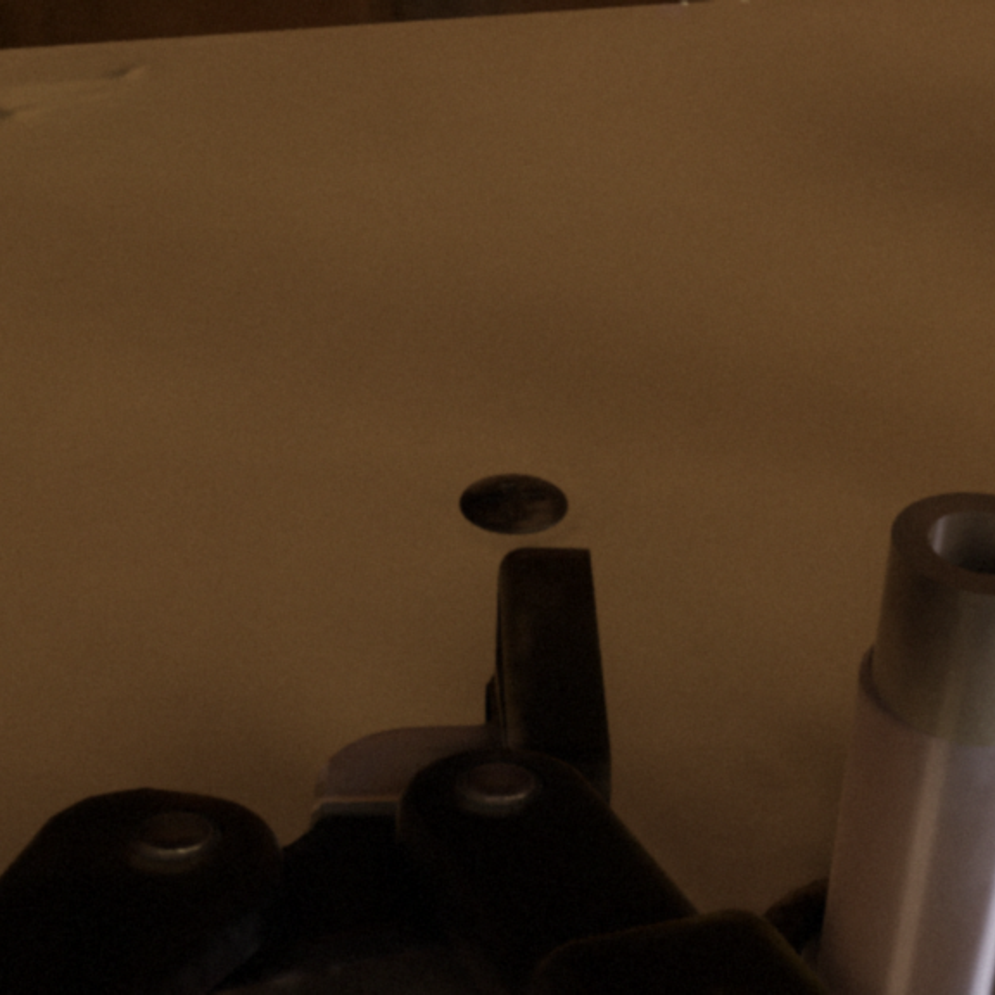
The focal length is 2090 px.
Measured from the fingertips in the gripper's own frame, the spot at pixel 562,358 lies 26mm left, 13mm down and 116mm forward.
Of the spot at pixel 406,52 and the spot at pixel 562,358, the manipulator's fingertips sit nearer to the spot at pixel 562,358.
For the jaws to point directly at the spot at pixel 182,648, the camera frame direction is down.
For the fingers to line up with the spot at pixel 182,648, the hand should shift 68mm left.
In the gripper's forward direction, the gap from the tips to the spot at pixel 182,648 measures 48mm.
